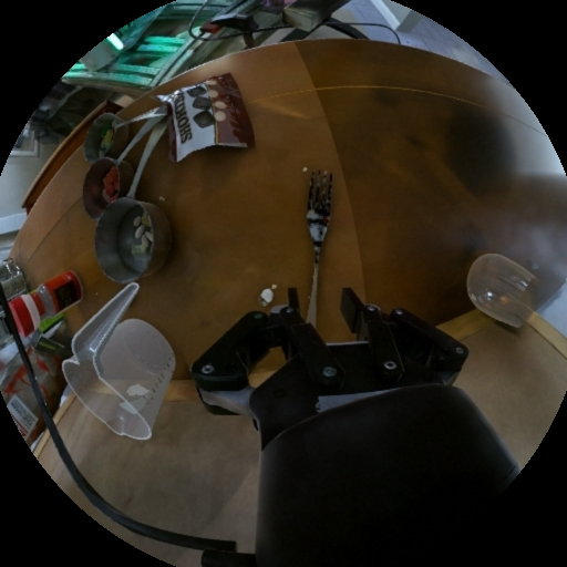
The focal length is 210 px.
As the crow flies, the clear glass at (503,300) to the clear jug at (116,382) is 0.399m.
The fork at (322,215) has a depth from the camera of 0.188m.
Relative to the clear glass at (503,300), the metal measuring cups at (117,249) is further back by 0.056m.
From where the picture was taken, point (366,76) is about 0.132m away.
In the comparison between point (289,506) and the snack wrapper at (225,122), the closer to the camera is point (289,506).
